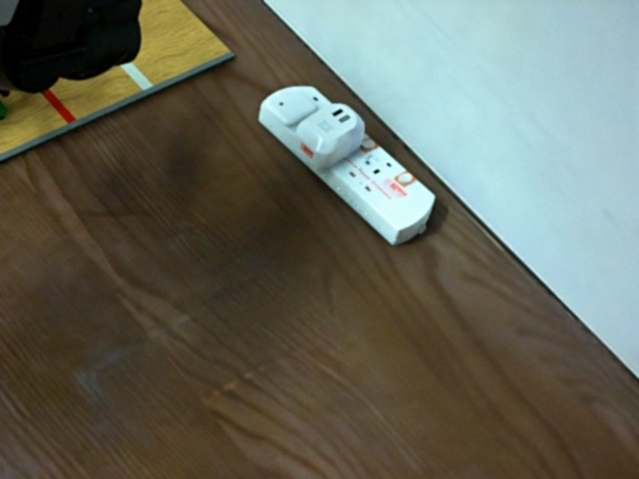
the white power strip located at (409, 212) / the spot at (41, 242) distance (m)	0.3
the usb charger block located at (335, 141) / the spot at (184, 431) distance (m)	0.3
the spot at (430, 347) / the spot at (22, 159) distance (m)	0.4
the spot at (253, 48) / the spot at (566, 228) distance (m)	0.4
viewer distance to the white power strip located at (409, 212) (m)	1.3
the spot at (430, 347) z distance from camera (m)	1.3
the spot at (253, 48) minus the spot at (41, 242) depth (m)	0.2
estimated depth of the spot at (184, 431) (m)	1.2
